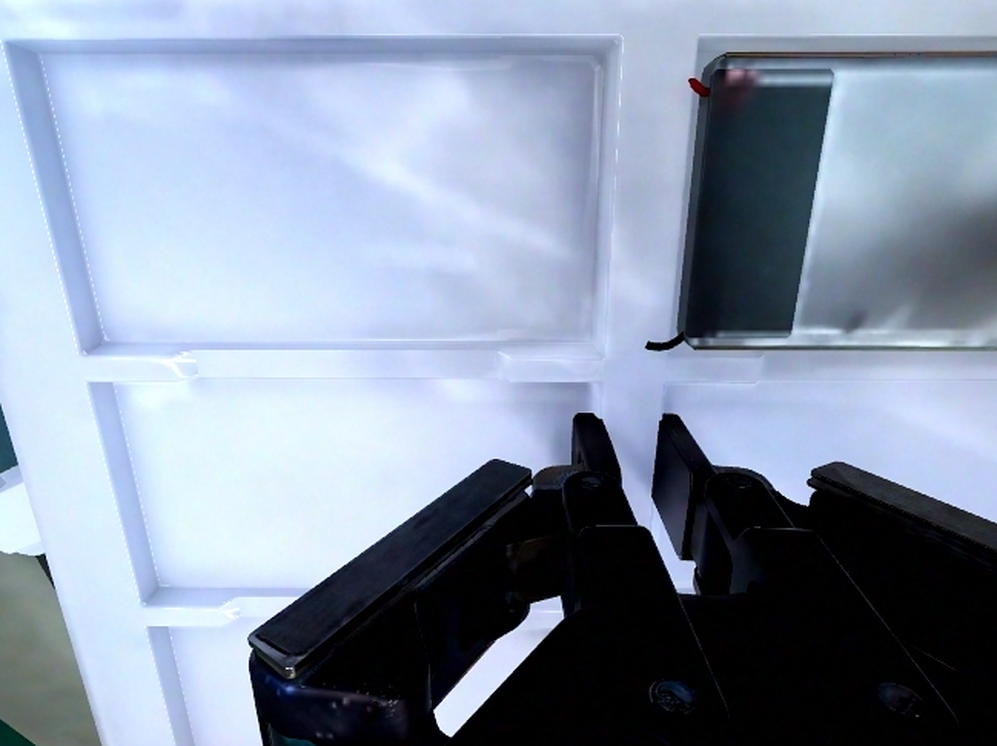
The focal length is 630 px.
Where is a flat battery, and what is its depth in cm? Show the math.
Pixel: (893, 175)
Endpoints: (867, 52), (867, 349)
Size in the image = 349 - 52 = 297 px
Physical size ≈ 6.4 cm
Distance from the camera = focal length * physical size / size in the image = 630 * 6.4 / 297 = 13.6 cm
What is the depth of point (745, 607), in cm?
9.4
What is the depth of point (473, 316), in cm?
15.9
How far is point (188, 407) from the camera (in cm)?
16.9
